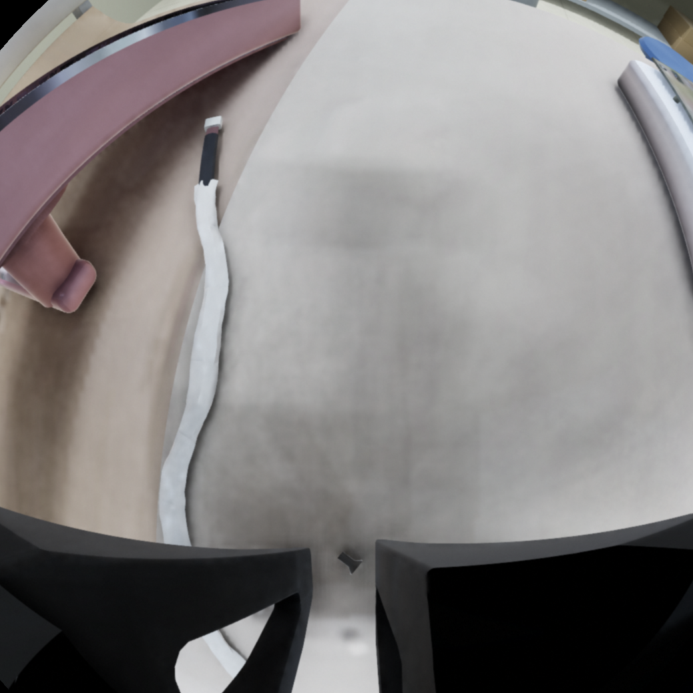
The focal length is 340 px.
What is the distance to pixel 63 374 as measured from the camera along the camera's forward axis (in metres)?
0.105

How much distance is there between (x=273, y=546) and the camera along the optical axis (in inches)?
3.36

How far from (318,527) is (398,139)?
0.129 metres

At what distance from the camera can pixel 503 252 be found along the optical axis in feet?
0.308

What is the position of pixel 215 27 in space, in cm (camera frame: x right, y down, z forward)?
(-5.3, -12.0, 8.1)

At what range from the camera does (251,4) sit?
0.289 ft

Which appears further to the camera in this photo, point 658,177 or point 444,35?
point 444,35

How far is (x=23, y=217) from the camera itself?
53 millimetres

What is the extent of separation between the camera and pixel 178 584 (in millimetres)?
25

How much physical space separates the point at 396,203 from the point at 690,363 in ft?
0.411

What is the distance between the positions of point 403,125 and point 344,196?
0.131 ft

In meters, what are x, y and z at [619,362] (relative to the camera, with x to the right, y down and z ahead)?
(0.087, 0.004, 0.084)

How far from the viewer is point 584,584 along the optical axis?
0.063ft

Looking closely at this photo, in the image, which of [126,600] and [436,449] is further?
[436,449]

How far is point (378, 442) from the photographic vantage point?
0.088 meters

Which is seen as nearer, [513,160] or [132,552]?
[132,552]

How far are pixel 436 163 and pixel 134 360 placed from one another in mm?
123
